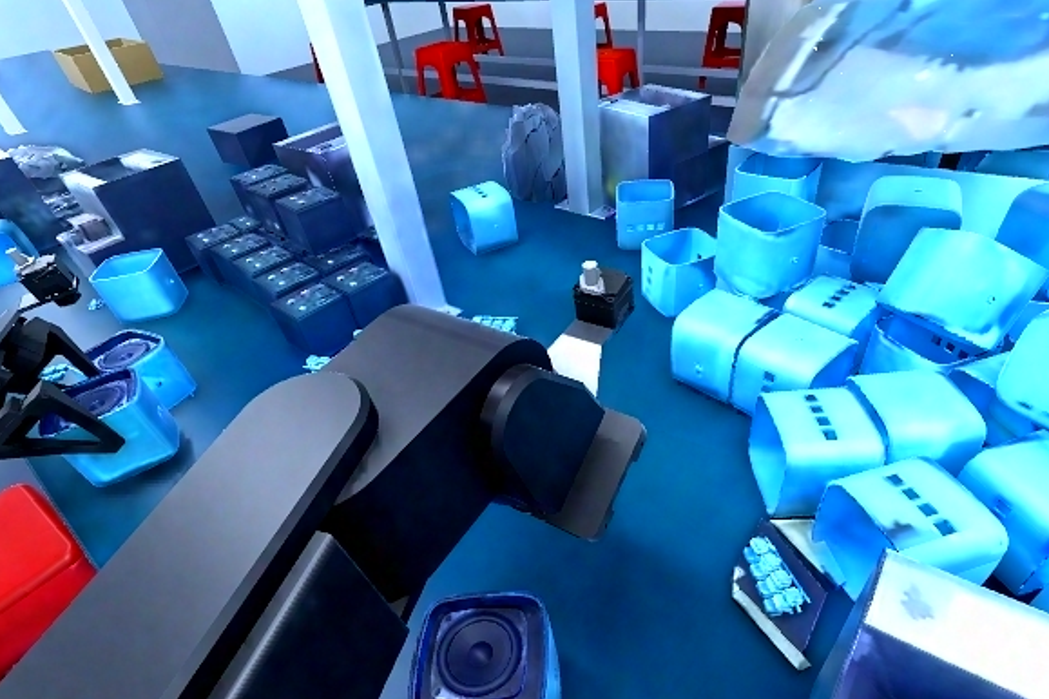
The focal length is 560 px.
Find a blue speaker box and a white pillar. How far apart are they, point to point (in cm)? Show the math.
Blue speaker box: at (151, 422), depth: about 48.2 cm
White pillar: at (363, 122), depth: about 52.7 cm
Gap across the image: about 33.1 cm
Depth gap = 52.7 - 48.2 = 4.5 cm
Straight-line distance = sqrt(gap across the image^2 + depth gap^2) = sqrt(33.1^2 + 4.5^2) = 33.4 cm
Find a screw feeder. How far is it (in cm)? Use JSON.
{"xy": [903, 620], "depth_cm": 20.9}
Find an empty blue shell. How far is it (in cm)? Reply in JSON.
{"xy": [808, 422], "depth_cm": 38.4}
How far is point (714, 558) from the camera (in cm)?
40.0
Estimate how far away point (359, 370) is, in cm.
19.3
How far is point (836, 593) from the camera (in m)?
0.372
